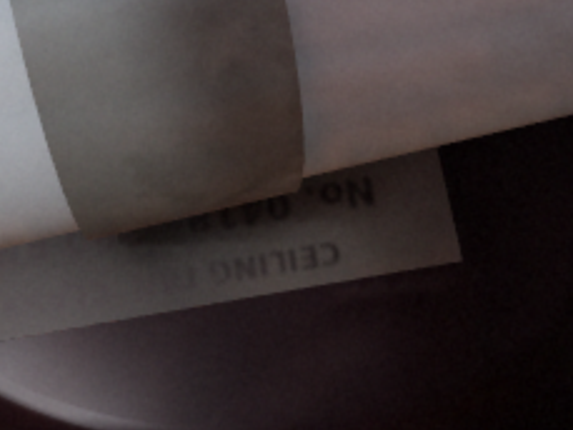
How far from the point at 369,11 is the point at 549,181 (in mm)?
49

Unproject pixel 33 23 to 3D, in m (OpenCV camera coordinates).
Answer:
(-0.014, -0.010, 0.044)

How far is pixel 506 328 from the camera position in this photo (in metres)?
0.087

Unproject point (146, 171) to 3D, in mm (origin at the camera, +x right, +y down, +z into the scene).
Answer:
(-8, -3, 49)

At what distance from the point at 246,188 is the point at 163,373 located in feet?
0.121

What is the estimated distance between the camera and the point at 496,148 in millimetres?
90

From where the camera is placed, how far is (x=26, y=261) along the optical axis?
0.281 feet

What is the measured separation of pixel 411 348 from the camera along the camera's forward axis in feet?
0.282

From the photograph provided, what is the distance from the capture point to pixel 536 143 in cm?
9.1

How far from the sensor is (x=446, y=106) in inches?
2.09

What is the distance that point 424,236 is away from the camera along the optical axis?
0.088 meters

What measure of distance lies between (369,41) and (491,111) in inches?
0.46

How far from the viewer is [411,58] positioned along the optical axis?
5.0 cm

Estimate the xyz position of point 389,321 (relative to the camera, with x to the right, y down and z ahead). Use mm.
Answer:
(11, 11, 86)

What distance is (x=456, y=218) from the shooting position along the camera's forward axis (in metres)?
0.089
